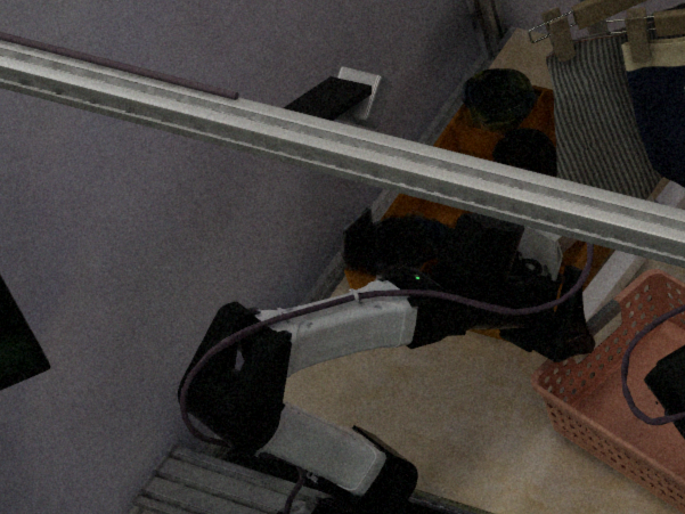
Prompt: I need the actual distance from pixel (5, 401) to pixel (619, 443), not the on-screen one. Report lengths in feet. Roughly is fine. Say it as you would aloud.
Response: Two feet.

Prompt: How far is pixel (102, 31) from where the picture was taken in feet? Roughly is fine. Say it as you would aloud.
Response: Eleven feet.

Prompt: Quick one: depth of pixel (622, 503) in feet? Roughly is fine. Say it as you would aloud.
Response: Eleven feet.

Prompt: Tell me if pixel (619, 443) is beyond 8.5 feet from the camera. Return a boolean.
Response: True

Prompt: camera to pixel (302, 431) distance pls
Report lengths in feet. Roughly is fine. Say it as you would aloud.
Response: Eleven feet.

